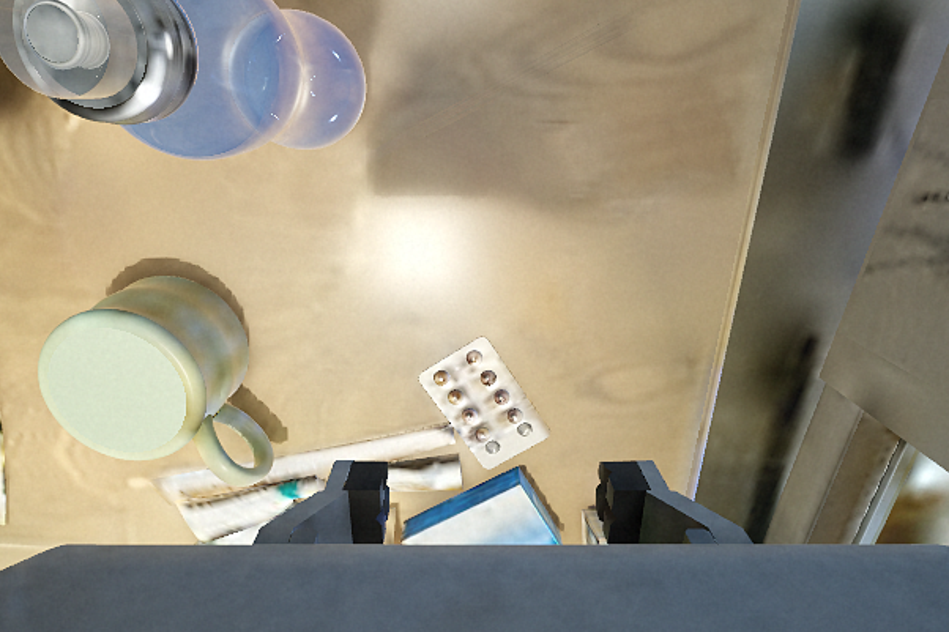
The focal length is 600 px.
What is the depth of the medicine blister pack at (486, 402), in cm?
44.8
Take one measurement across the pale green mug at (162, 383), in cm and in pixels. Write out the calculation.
Real size ≈ 12.2 cm
Endpoints: (144, 460), (187, 279)
Size in the image = √((187 − 144)² + (460 − 279)²) = 186 px
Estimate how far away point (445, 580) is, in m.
0.11
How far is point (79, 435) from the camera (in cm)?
37.0
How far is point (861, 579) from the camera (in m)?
0.11
